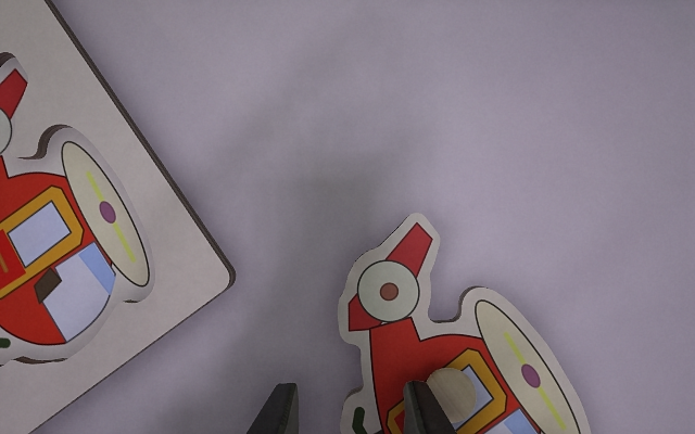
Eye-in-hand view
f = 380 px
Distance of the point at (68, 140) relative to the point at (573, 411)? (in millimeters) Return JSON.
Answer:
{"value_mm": 156}
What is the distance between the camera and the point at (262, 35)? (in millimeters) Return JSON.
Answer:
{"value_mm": 109}
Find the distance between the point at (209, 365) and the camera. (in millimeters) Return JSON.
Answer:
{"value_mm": 104}
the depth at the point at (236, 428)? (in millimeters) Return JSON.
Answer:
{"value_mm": 103}
